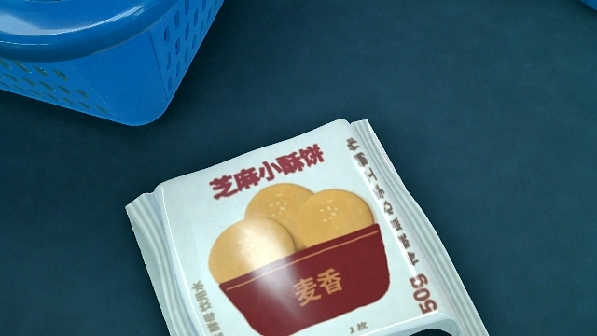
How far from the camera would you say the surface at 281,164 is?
21.0 cm
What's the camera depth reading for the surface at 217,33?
27.6 cm
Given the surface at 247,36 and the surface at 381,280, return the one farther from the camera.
the surface at 247,36
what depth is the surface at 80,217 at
23.5 cm
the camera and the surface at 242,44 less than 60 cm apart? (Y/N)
Y
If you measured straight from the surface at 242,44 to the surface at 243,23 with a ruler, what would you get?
1.2 cm
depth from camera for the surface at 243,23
27.8 cm
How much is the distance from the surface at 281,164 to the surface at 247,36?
8.9 cm
